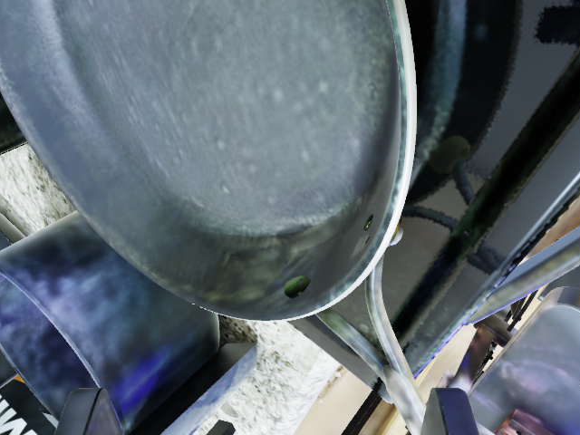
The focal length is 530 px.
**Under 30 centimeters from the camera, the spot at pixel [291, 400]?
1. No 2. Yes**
1

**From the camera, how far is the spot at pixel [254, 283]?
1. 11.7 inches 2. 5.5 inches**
1

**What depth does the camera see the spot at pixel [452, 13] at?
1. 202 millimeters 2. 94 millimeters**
1

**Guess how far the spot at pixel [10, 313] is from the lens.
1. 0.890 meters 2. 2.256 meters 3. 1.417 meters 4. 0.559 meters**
4

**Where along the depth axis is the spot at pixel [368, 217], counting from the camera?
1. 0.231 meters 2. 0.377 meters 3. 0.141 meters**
1

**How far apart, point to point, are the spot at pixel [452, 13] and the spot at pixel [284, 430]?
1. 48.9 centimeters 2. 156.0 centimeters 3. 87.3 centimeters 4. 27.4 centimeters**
1

